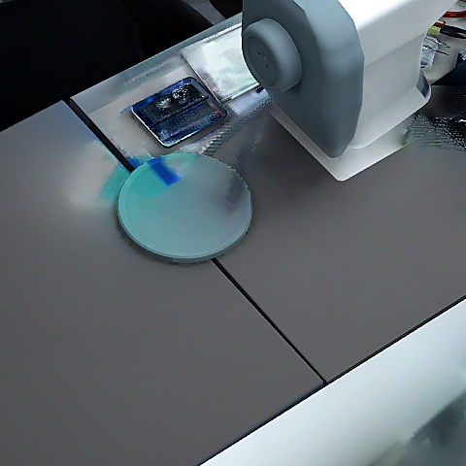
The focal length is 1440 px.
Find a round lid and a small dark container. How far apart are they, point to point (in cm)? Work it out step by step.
Round lid: pixel (207, 202), depth ~ 161.0 cm
Small dark container: pixel (149, 111), depth ~ 170.5 cm
Gap across the image ~ 12.8 cm
Depth gap = 170.5 - 161.0 = 9.5 cm
Distance = sqrt(gap across the image**2 + depth gap**2) = sqrt(12.8**2 + 9.5**2) = 15.9 cm
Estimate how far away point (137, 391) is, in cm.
147.1
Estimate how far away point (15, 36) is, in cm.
210.9
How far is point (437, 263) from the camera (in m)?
1.57
